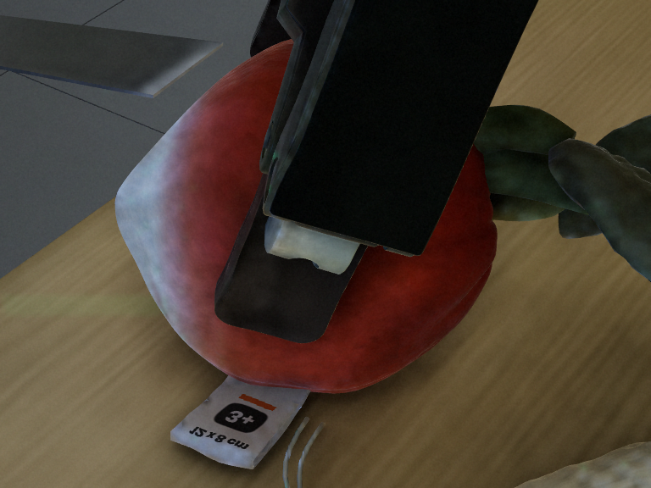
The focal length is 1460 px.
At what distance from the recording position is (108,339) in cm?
33.6

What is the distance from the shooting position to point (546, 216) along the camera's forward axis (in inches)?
12.84

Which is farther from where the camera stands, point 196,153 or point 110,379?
point 110,379

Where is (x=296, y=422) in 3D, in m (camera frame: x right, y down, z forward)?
(-0.006, 0.039, 0.318)

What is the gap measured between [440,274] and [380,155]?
3.10 inches

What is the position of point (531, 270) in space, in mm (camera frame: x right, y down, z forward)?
(51, 7, 365)

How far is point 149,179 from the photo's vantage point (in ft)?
1.011

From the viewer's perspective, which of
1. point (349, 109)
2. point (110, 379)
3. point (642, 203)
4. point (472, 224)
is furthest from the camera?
point (110, 379)

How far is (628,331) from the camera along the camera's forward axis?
0.349 meters

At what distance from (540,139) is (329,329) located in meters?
0.058

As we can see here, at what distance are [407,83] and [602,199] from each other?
2.98 inches

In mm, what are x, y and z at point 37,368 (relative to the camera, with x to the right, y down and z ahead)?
(-64, 28, 327)

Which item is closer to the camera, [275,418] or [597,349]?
[275,418]

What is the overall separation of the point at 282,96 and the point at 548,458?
0.112 metres

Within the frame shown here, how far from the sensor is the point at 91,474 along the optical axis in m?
0.303

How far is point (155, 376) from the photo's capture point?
327 mm

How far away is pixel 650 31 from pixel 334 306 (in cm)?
23.0

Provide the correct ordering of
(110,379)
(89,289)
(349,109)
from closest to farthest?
1. (349,109)
2. (110,379)
3. (89,289)

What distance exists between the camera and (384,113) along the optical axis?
0.217 m

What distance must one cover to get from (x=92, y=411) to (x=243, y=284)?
64 millimetres

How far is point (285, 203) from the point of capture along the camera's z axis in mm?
226

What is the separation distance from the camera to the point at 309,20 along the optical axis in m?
0.246

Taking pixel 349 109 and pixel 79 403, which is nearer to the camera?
pixel 349 109
